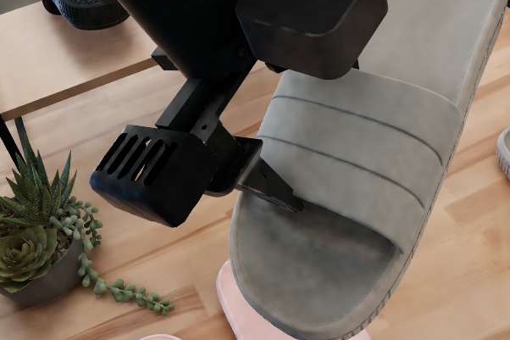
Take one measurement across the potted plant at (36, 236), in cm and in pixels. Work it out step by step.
Physical span ≈ 13.0 cm
Endpoints: (4, 296), (69, 176)
Span in pixels = √((69 - 4)² + (296 - 176)²) = 136 px
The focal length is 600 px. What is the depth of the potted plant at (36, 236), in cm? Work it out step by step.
Distance from the camera = focal length × physical span / span in pixels = 600 × 13.0 / 136 = 57.4 cm
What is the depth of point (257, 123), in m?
0.75
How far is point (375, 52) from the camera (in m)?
0.36
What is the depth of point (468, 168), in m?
0.65
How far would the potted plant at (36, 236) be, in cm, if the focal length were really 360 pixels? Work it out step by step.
Distance from the camera = focal length × physical span / span in pixels = 360 × 13.0 / 136 = 34.4 cm
